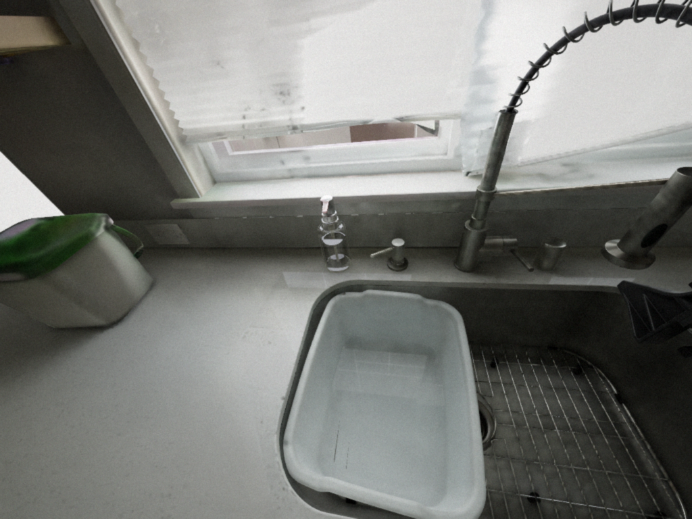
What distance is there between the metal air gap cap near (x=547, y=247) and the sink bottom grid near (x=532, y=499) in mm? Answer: The vector from the metal air gap cap near (x=547, y=247) to the sink bottom grid near (x=532, y=499) has a length of 474 mm.
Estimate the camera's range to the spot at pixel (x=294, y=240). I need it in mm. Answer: The spot at pixel (x=294, y=240) is at a depth of 723 mm.
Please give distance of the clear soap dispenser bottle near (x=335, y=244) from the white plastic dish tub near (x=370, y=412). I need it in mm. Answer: Between the clear soap dispenser bottle near (x=335, y=244) and the white plastic dish tub near (x=370, y=412), the distance is 385 mm.
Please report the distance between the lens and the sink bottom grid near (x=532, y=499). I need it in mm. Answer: The camera sees the sink bottom grid near (x=532, y=499) at a depth of 460 mm.
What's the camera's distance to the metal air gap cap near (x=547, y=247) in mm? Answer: Judging by eye, the metal air gap cap near (x=547, y=247) is 533 mm from the camera.
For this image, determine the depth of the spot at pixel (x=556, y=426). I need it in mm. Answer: Measured from the camera, the spot at pixel (x=556, y=426) is 532 mm away.
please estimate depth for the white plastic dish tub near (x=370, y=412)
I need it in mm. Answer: Seen from the camera, the white plastic dish tub near (x=370, y=412) lies at a depth of 568 mm.
